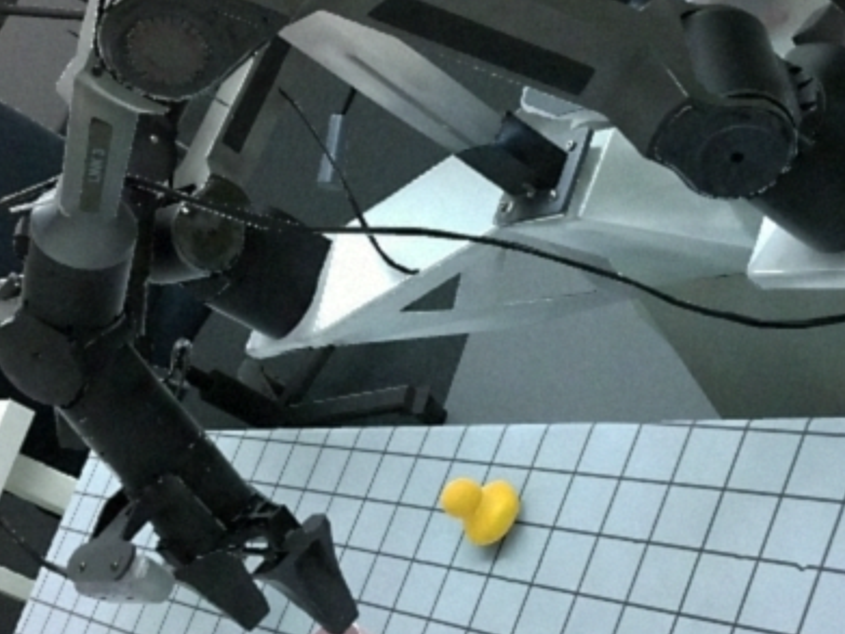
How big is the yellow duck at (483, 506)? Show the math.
True size: about 4.9 cm
Edges: (457, 480), (507, 531)
Size in the image = sqrt((507 - 457)^2 + (531 - 480)^2) = 71 px
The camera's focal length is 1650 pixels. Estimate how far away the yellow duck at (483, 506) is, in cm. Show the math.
Distance = focal length * true size / size in the image = 1650 * 4.9 / 71 = 113.9 cm
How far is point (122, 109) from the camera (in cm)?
81.6
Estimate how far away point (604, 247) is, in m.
1.239
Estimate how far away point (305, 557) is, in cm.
99.0
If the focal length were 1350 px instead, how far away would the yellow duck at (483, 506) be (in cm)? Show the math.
Distance = focal length * true size / size in the image = 1350 * 4.9 / 71 = 93.2 cm
